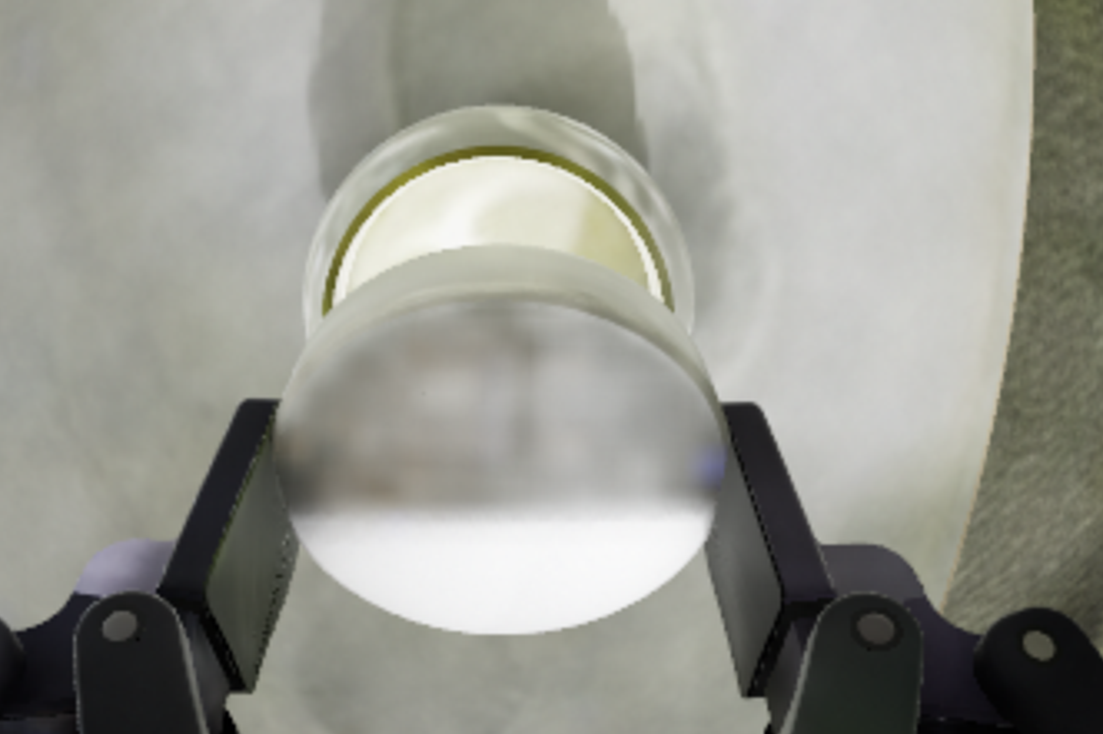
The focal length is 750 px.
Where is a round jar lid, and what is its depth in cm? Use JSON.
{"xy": [493, 503], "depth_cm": 9.8}
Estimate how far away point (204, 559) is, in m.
0.075
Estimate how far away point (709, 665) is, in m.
0.202
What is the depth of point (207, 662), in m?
0.073
